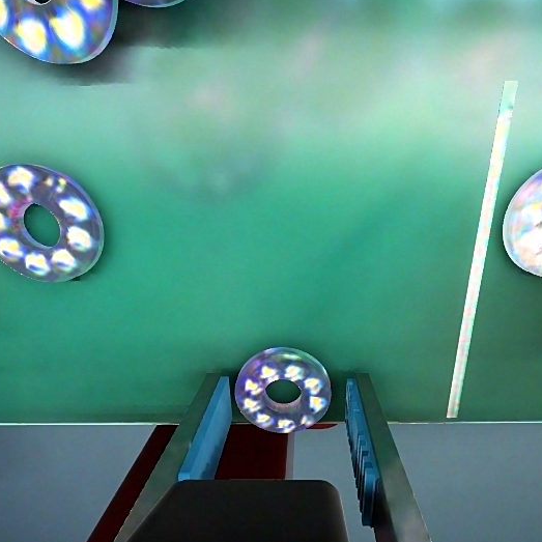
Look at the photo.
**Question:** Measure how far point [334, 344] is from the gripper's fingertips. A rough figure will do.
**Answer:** 3cm

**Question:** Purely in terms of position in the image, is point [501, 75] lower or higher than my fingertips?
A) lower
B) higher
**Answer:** B) higher

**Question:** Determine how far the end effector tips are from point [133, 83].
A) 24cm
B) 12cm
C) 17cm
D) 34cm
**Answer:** B) 12cm

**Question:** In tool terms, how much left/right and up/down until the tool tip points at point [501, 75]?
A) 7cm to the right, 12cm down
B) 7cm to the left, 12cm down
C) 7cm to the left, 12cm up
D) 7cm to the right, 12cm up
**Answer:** D) 7cm to the right, 12cm up

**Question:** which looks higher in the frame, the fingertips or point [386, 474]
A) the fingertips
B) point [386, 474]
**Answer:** A) the fingertips

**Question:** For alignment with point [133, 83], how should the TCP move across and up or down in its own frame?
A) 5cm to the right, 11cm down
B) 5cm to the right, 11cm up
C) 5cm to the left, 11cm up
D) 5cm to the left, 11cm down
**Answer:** C) 5cm to the left, 11cm up

